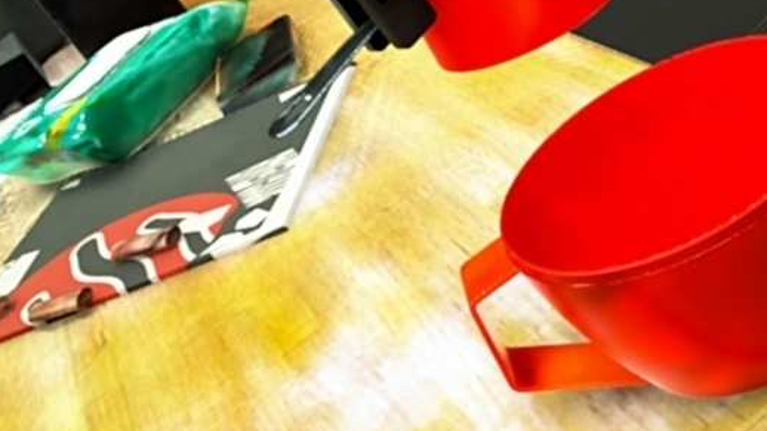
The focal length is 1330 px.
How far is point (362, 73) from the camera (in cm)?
96.4
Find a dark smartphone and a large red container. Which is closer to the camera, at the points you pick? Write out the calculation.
Dark smartphone: at (279, 65), depth: about 102.6 cm
Large red container: at (683, 206), depth: about 55.8 cm
Depths: 55.8 < 102.6
Answer: large red container
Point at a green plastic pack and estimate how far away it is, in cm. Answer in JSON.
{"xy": [107, 111], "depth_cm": 103.9}
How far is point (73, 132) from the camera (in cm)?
102.6
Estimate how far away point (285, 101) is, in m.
0.983
